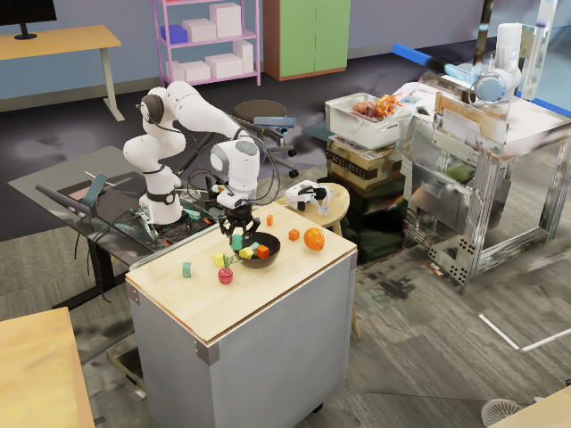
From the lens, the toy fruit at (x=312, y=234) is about 2.02 meters away.
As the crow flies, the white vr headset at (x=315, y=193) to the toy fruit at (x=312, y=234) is 0.56 meters.
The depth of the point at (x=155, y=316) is 1.87 meters.
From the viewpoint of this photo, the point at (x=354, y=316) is 2.87 meters away.
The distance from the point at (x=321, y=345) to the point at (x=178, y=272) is 0.64 meters.
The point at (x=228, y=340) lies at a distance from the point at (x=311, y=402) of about 0.75 meters.
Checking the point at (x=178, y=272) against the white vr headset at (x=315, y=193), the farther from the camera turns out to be the white vr headset at (x=315, y=193).
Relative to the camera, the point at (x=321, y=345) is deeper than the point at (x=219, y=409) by 0.34 meters.
